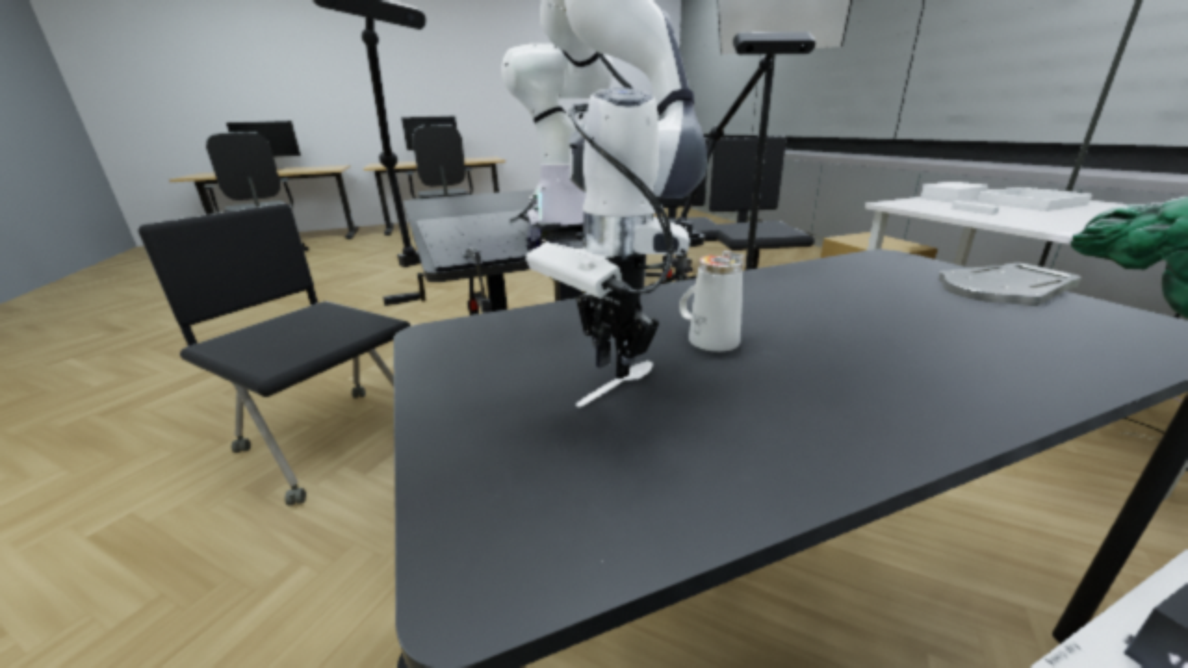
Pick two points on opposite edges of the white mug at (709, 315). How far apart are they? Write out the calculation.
Real span: about 12.5 cm
Opposite edges: (708, 350), (712, 274)
Apparent span = sqrt((712 - 708)^2 + (350 - 274)^2) = 76 px
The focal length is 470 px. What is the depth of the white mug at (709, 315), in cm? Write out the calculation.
Depth = focal length * real span / apparent span = 470 * 12.5 / 76 = 77.3 cm
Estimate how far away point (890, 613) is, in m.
1.134
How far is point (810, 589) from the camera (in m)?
1.199
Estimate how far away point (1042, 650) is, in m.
1.046
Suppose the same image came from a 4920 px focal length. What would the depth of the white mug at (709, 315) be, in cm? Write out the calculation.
Depth = focal length * real span / apparent span = 4920 * 12.5 / 76 = 809.2 cm
